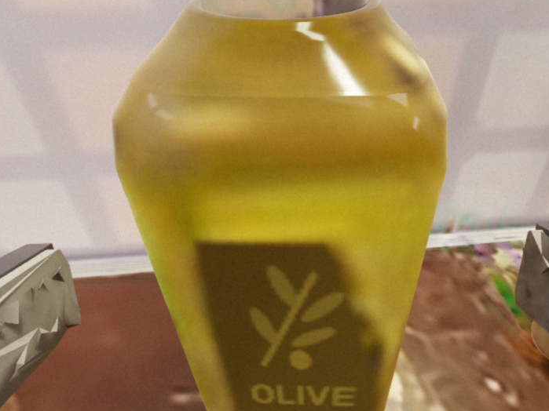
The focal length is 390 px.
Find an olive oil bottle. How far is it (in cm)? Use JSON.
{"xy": [239, 201], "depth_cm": 4.5}
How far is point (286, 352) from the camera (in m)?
0.066
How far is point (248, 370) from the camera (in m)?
0.070
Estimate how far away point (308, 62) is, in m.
0.040
